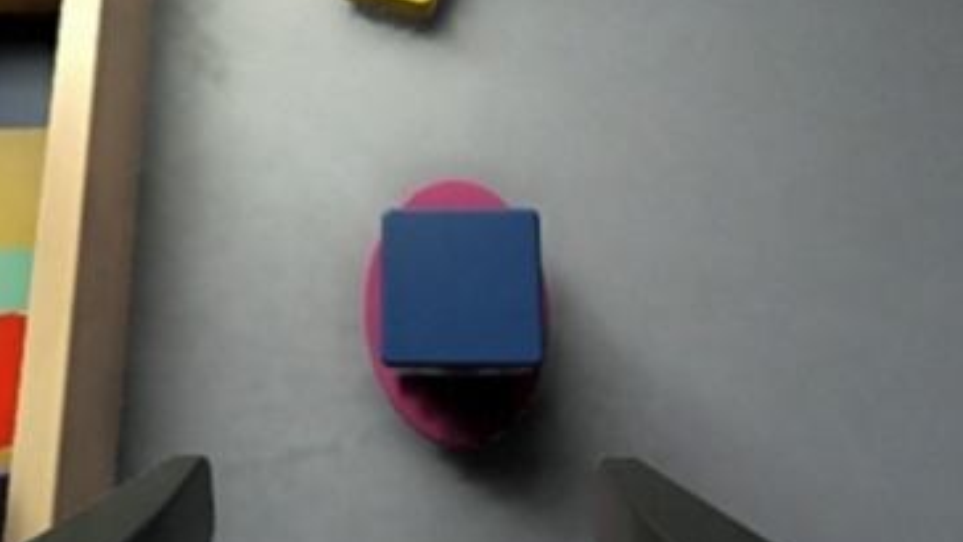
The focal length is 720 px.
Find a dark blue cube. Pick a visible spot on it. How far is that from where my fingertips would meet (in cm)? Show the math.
Where the fingertips would meet: at (403, 497), depth ≈ 8.4 cm
Dark blue cube: at (482, 315), depth ≈ 12.8 cm
Ahead = object depth - fingertip depth = 12.8 - 8.4 = 4.4 cm
Right of the fingertips ≈ 1.3 cm
Down from the fingertips ≈ -1.7 cm
Distance = sqrt(ahead^2 + right^2 + down^2) = sqrt(4.4^2 + 1.3^2 + (-1.7)^2) = 4.9 cm
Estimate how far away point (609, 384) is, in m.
0.169
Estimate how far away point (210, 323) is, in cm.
17.3
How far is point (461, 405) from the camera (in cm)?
15.3
